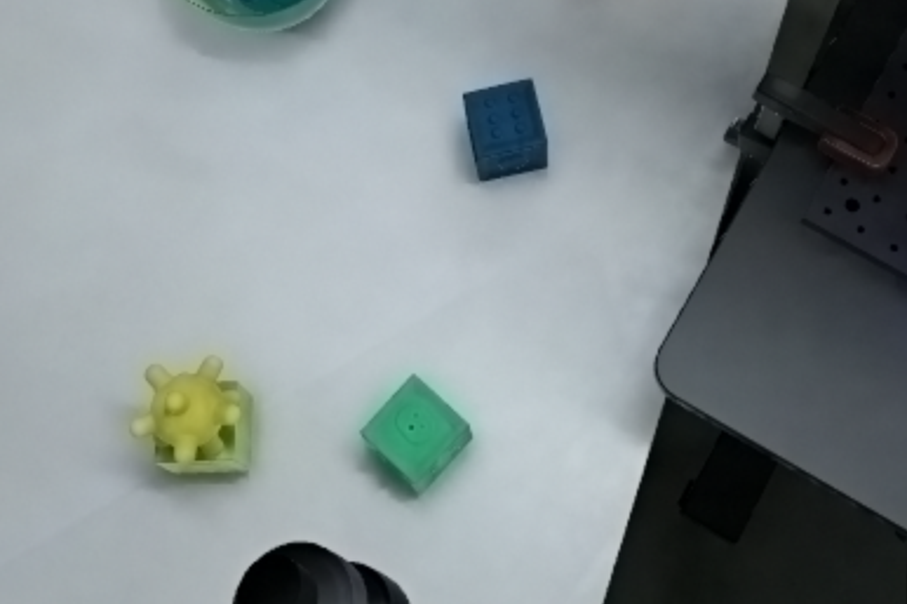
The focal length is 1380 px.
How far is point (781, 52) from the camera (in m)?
1.819
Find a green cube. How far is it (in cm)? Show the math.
Position in the image: (412, 431)
Opposite edges: (385, 404), (448, 462)
Apparent span = √((448 - 385)² + (462 - 404)²) = 86 px
Physical span ≈ 6.3 cm
Depth = focal length × physical span / apparent span = 1380 × 6.3 / 86 = 101.1 cm
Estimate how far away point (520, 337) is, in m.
1.028
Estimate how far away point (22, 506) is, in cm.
97.6
